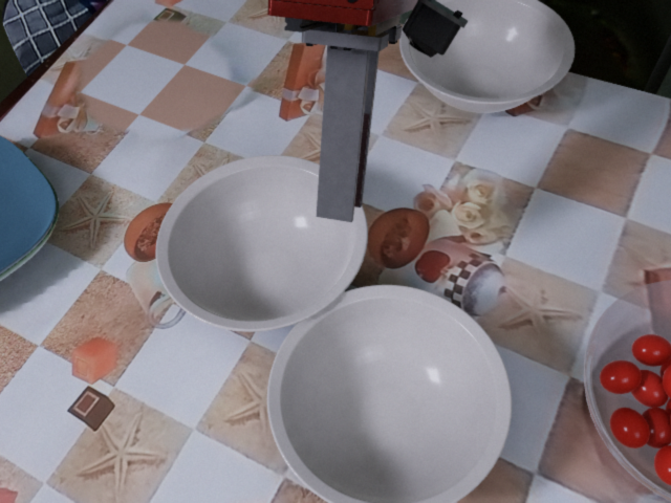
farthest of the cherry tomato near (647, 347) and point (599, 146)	Point (599, 146)
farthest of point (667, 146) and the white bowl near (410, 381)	Point (667, 146)
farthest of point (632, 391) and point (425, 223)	Point (425, 223)
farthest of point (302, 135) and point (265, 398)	Point (302, 135)
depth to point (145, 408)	41.0 cm
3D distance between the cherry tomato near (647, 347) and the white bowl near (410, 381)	14.2 cm
